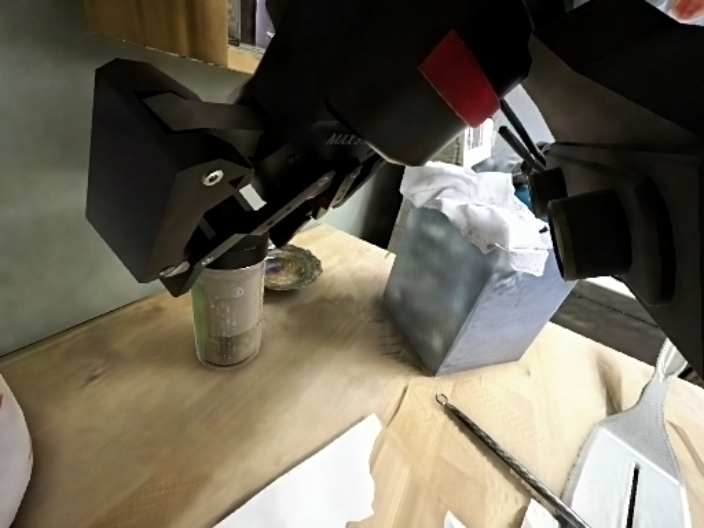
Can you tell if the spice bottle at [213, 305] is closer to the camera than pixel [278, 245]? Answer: Yep
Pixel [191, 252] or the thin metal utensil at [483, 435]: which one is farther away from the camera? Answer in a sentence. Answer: Between pixel [191, 252] and the thin metal utensil at [483, 435], the one lying at greater depth is the thin metal utensil at [483, 435].
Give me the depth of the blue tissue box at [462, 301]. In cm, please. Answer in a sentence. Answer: The blue tissue box at [462, 301] is at a depth of 21 cm.
